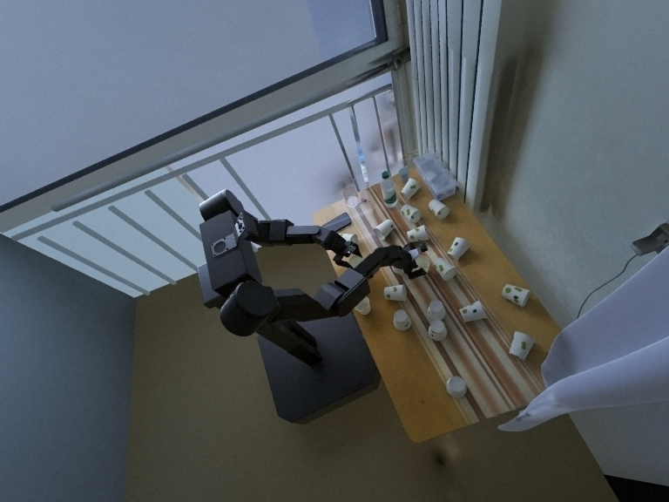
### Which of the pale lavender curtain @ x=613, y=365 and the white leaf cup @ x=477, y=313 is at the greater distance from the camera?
Of the two, the pale lavender curtain @ x=613, y=365 and the white leaf cup @ x=477, y=313, the farther is the white leaf cup.

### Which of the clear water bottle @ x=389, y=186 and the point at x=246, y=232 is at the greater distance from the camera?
Of the two, the clear water bottle @ x=389, y=186 and the point at x=246, y=232, the farther is the clear water bottle @ x=389, y=186.

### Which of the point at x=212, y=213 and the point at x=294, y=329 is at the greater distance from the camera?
Of the two, the point at x=212, y=213 and the point at x=294, y=329, the farther is the point at x=294, y=329.

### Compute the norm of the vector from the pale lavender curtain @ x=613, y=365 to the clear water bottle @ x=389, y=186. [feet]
Going straight from the pale lavender curtain @ x=613, y=365 to the clear water bottle @ x=389, y=186 covers 3.9 feet.

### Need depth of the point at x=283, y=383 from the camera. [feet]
Seen from the camera, the point at x=283, y=383 lies at a depth of 6.4 feet.

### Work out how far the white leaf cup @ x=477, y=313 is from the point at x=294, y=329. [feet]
The Euclidean distance from the white leaf cup @ x=477, y=313 to the point at x=294, y=329 measures 2.8 feet.

